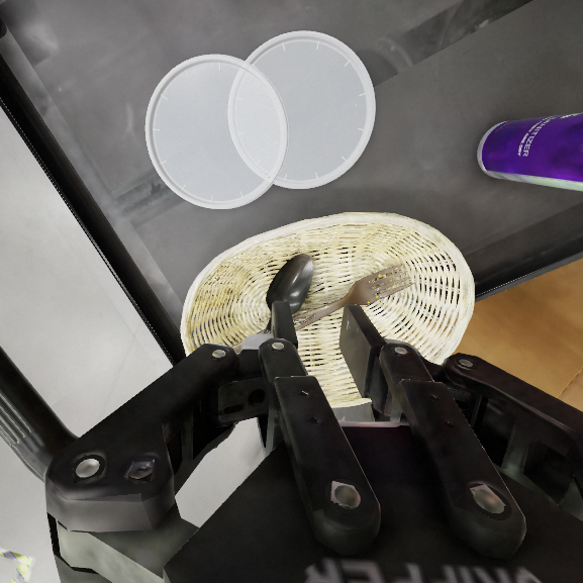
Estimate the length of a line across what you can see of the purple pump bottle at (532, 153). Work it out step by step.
Physical size ≈ 4.5 cm
Edge pixels: (532, 118), (532, 183)
Size in pixels = 183 − 118 = 65 px
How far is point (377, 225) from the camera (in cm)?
29.6
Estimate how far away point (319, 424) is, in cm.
8.0
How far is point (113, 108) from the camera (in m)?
0.316
